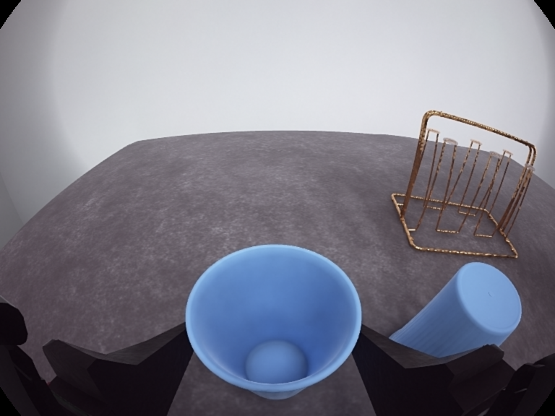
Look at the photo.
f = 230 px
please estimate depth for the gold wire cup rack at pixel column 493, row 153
Close to 0.191 metres.
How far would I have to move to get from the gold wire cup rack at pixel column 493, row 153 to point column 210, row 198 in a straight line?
Best guess: 0.437 metres.
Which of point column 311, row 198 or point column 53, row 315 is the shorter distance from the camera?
Pretty sure it's point column 53, row 315.
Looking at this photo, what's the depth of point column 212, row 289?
0.111 metres or so.
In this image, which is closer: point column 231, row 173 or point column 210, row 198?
The nearer one is point column 210, row 198.
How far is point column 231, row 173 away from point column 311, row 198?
Looks like 0.185 metres.
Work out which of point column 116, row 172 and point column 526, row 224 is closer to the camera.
Point column 526, row 224 sits closer.
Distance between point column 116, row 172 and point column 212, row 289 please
About 0.588 metres, straight-line.
